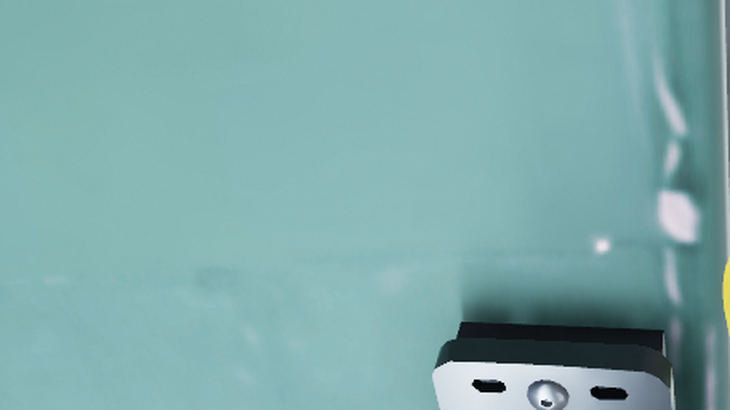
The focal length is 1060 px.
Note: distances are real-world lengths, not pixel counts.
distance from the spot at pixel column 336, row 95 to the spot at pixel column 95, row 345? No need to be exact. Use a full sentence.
Measured in 3D, the distance from the spot at pixel column 336, row 95 to the spot at pixel column 95, row 345 is 17 cm.
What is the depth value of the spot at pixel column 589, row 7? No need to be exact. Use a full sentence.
The camera sees the spot at pixel column 589, row 7 at a depth of 27 cm.
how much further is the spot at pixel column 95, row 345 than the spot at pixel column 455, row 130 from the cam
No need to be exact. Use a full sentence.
How much farther the spot at pixel column 95, row 345 is than the spot at pixel column 455, row 130 from the camera: 11 cm.
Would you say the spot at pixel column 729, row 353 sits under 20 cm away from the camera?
no
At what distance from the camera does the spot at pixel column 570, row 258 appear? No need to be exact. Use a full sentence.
The camera sees the spot at pixel column 570, row 258 at a depth of 32 cm.
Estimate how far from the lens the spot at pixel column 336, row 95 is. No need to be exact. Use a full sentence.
Seen from the camera, the spot at pixel column 336, row 95 lies at a depth of 31 cm.
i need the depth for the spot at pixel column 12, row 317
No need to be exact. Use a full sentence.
Measured from the camera, the spot at pixel column 12, row 317 is 41 cm away.
